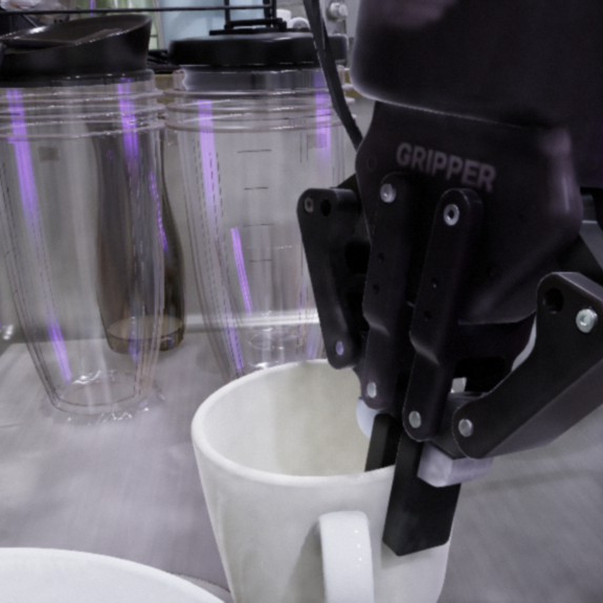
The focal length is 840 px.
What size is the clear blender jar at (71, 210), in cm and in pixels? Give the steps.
Physical span ≈ 19.0 cm
Edge pixels: (65, 80), (81, 424)
Apparent span = sqrt((81 - 65)^2 + (424 - 80)^2) = 344 px
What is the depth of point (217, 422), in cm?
29.4
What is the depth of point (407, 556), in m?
0.257
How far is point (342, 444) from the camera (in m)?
0.327
